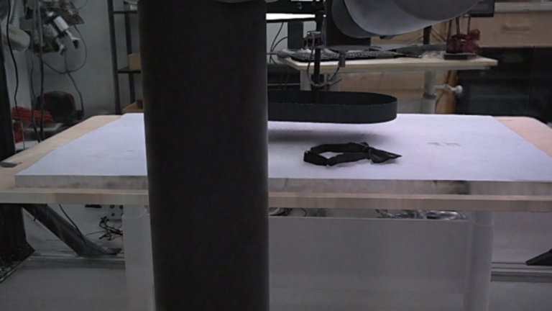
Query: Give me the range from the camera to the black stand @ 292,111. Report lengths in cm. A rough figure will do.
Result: 102 centimetres
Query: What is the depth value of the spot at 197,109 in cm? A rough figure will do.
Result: 58 centimetres
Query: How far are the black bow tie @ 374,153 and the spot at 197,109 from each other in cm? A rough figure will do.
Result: 42 centimetres
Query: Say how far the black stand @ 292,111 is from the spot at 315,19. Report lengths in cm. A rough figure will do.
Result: 19 centimetres
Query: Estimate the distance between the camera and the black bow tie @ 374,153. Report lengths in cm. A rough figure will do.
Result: 94 centimetres
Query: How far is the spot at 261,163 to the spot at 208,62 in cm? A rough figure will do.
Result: 12 centimetres
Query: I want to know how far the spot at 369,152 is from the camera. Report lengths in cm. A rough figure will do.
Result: 94 centimetres
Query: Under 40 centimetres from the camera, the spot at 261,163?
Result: no
